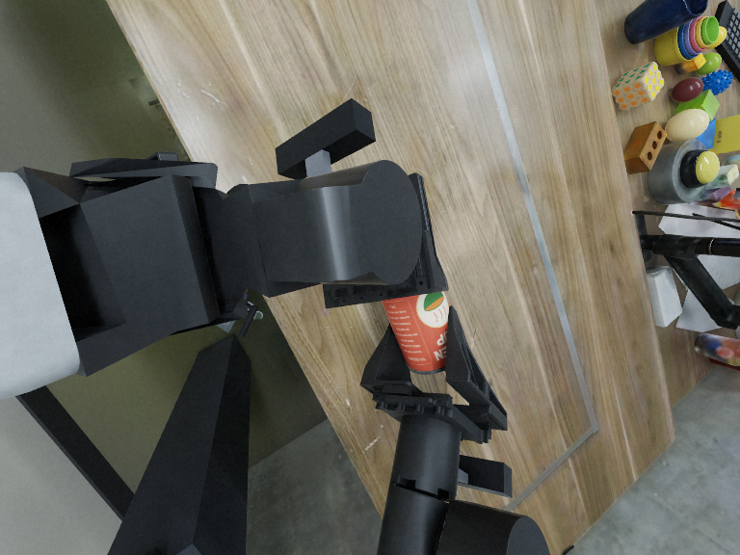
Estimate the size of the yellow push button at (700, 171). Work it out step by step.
Physical span ~ 8.2 cm
Opposite edges: (700, 149), (700, 186)
Span in pixels = 186 - 149 = 37 px
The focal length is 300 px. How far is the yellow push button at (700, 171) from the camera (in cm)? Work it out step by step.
Distance from the camera = focal length * physical span / span in pixels = 300 * 8.2 / 37 = 66.5 cm
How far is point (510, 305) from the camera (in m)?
0.552
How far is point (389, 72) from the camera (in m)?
0.431
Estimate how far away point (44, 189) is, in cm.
9.2
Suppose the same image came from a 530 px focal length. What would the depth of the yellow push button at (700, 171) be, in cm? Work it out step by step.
Distance from the camera = focal length * physical span / span in pixels = 530 * 8.2 / 37 = 117.5 cm
